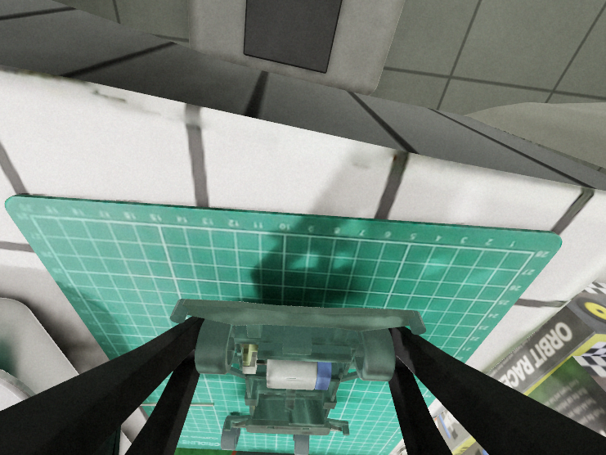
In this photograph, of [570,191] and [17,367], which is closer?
[570,191]

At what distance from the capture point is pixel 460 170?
0.089m

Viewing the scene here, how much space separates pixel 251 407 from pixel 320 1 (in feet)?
2.282

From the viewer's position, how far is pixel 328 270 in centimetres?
11.4

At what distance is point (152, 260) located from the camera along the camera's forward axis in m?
0.113

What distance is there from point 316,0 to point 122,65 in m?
0.601

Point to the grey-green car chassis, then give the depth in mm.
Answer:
[311, 355], 92 mm

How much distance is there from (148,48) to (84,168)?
99mm

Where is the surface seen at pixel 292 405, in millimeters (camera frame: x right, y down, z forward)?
(-6, 99, 143)

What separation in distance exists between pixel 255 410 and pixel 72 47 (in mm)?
200

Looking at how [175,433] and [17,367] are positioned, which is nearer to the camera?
[175,433]

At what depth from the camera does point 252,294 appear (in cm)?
12.4

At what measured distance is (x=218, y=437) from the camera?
0.242 m

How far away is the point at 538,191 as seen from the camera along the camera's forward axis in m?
0.093

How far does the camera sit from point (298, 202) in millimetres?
97

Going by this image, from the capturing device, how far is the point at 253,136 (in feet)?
0.274

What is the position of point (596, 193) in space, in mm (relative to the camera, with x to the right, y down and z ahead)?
(106, -12, 93)

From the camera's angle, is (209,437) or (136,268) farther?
(209,437)
